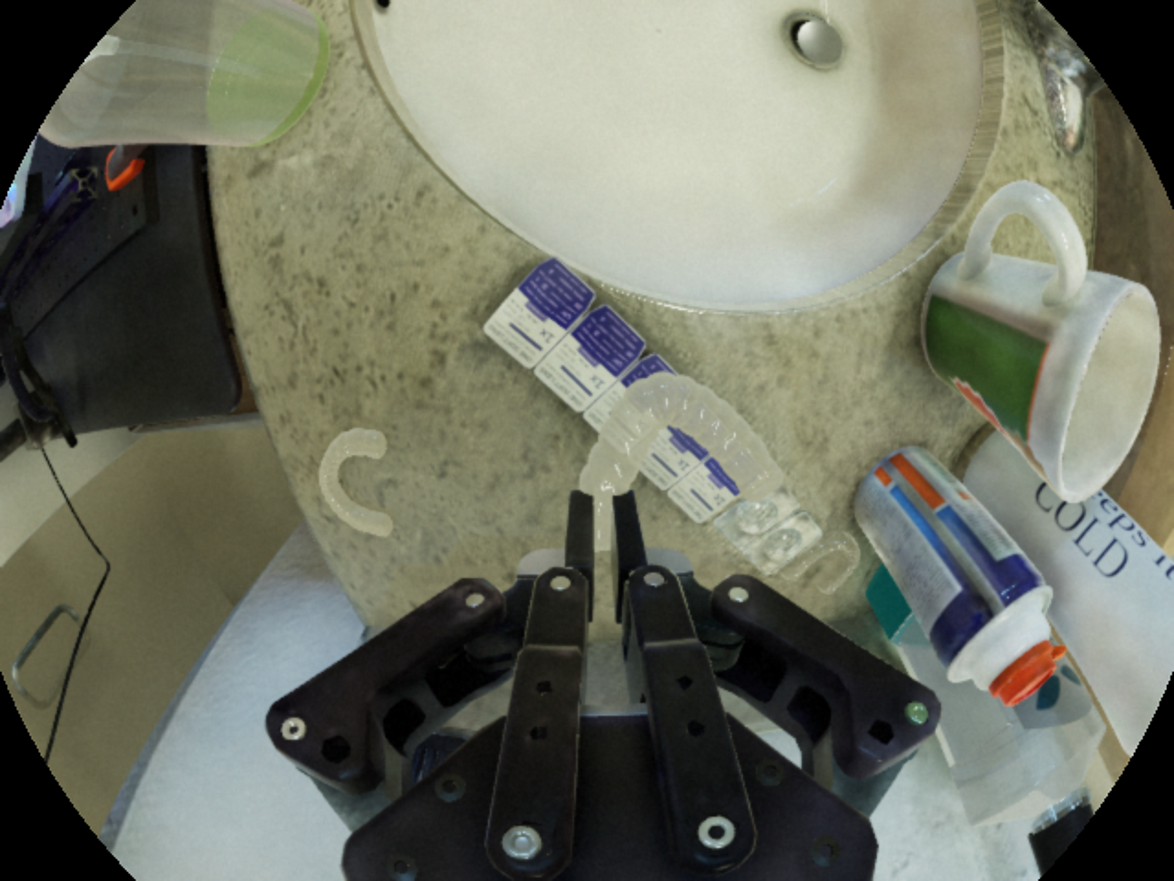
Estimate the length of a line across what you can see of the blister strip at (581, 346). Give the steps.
Real size: about 4.5 cm
Opposite edges: (545, 385), (616, 310)
Apparent size = sqrt((616 - 545)^2 + (385 - 310)^2) = 103 px
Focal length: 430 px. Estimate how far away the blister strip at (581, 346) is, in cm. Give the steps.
Depth = focal length * real size / apparent size = 430 * 4.5 / 103 = 18.8 cm
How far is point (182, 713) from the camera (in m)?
0.203
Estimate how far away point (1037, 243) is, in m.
0.136
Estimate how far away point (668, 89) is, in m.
0.232
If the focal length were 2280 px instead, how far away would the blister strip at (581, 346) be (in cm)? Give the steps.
Depth = focal length * real size / apparent size = 2280 * 4.5 / 103 = 99.6 cm
